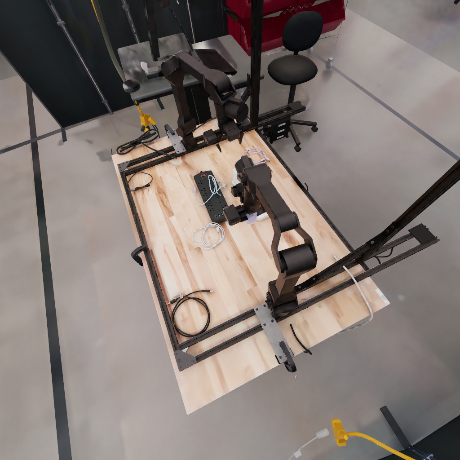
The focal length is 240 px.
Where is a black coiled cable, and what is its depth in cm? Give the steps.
Pixel: (206, 307)
Edge pixels: (190, 293), (194, 336)
Size in the image = sqrt((194 - 190)^2 + (336 - 293)^2) = 43 px
Physical size: about 15.1 cm
Distance = focal length * physical size / size in the image = 240 * 15.1 / 43 = 84.3 cm
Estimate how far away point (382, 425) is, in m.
1.336
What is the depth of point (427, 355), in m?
1.484
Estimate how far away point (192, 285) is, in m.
0.920
